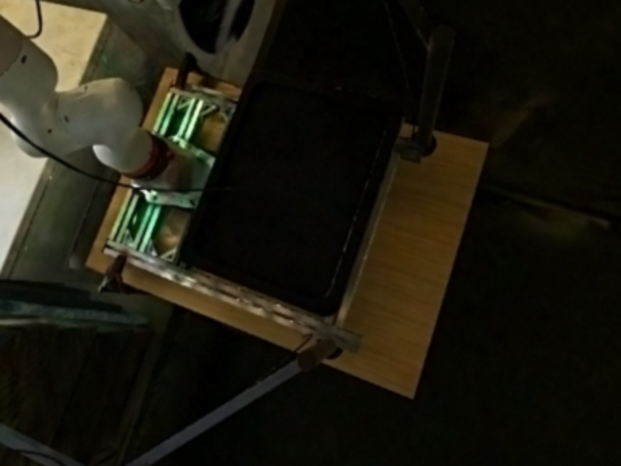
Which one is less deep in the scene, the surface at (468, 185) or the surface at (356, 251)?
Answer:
the surface at (356, 251)
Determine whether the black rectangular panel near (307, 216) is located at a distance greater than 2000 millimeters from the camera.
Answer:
no
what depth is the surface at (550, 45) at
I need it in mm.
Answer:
1882 millimeters
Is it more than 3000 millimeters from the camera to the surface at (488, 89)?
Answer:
no
